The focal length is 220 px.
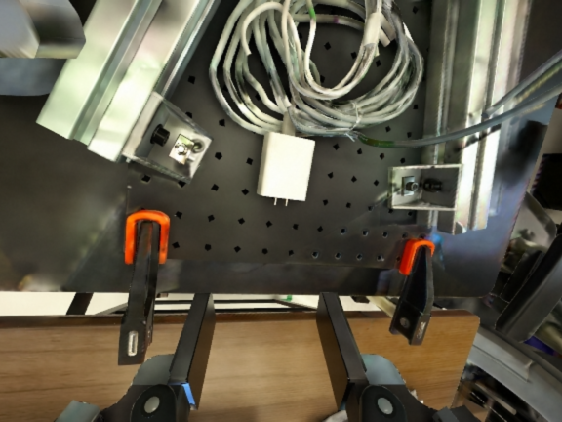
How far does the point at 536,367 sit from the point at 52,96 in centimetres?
85.0

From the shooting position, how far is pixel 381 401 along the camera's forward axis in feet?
0.219

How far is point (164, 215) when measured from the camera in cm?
15.9

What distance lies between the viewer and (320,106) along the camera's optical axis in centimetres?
17.6

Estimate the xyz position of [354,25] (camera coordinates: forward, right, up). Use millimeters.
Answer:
(184, 56, 147)

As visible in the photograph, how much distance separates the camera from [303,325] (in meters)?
0.252

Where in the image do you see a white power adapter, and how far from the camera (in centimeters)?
(288, 160), 17.1 centimeters

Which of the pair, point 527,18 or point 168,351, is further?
point 527,18

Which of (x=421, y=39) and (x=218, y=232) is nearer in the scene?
(x=218, y=232)

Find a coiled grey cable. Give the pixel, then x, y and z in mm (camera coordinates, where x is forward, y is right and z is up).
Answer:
(372, 102), at (187, 70, 87)

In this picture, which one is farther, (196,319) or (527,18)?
(527,18)

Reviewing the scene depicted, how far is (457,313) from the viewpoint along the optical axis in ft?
1.140

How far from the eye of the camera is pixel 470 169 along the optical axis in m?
0.204

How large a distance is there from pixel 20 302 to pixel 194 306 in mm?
1122

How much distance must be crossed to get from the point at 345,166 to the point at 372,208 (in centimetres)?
5.3

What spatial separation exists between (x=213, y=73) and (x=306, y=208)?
12.9cm

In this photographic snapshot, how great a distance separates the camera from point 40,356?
0.166 m

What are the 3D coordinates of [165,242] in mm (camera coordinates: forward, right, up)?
(159, -89, -24)

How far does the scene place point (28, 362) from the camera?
0.164 m
